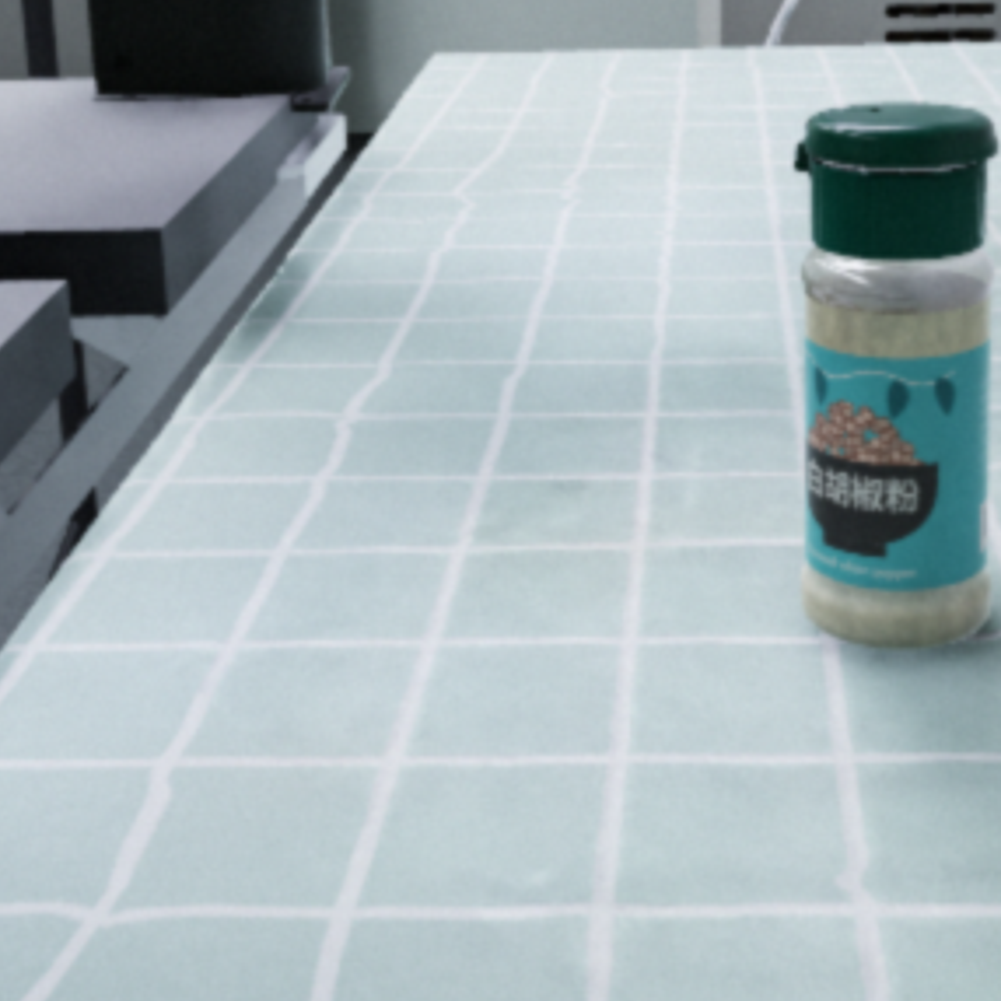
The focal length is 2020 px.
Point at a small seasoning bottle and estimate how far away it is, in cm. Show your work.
Location: (922, 565)
Opposite edges: (897, 263), (897, 650)
Apparent size = 650 - 263 = 387 px
Actual size ~ 7.6 cm
Distance = focal length * actual size / apparent size = 2020 * 7.6 / 387 = 39.7 cm
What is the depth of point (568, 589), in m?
0.422
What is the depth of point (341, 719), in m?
0.367
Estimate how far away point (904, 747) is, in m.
0.352
